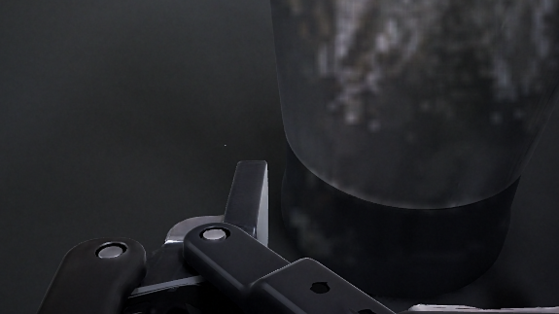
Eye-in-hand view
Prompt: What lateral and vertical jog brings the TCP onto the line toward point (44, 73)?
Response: You'd go 156 mm left and 1 mm up.

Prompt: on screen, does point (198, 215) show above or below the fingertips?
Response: In the photo, point (198, 215) is below the fingertips.

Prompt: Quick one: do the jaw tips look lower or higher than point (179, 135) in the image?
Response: In the image, the jaw tips appear lower than point (179, 135).

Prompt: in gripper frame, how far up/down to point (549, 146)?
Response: Shift 19 mm down.

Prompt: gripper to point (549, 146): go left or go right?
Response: The answer is right.

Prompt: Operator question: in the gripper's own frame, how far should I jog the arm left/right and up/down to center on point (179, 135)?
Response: Move the gripper 84 mm left and 14 mm down.

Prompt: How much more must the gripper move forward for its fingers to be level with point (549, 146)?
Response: Still 69 mm.

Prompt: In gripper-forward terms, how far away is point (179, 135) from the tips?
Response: Estimated 72 mm.

